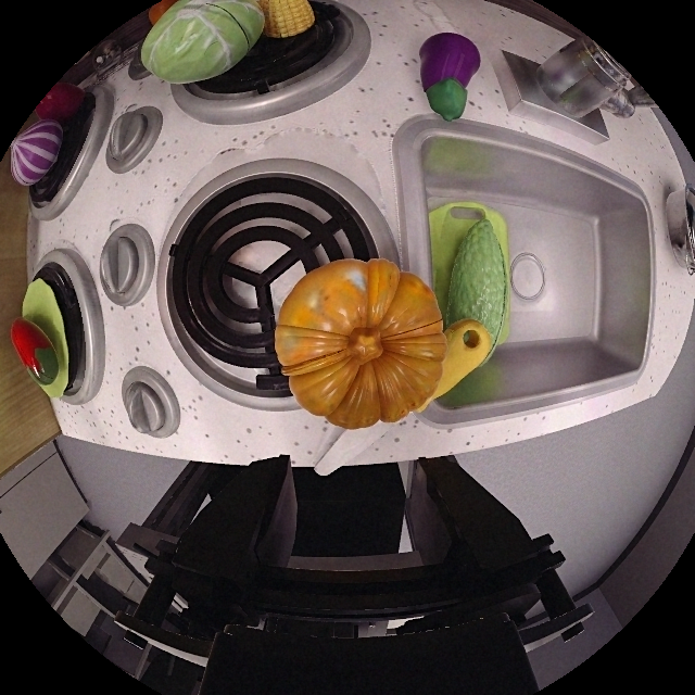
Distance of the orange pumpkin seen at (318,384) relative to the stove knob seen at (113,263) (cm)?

15.1 cm

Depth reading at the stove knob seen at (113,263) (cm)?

11.5 cm

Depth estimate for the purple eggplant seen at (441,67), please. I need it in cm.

8.8 cm

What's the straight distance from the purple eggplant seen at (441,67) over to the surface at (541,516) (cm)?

156.6 cm

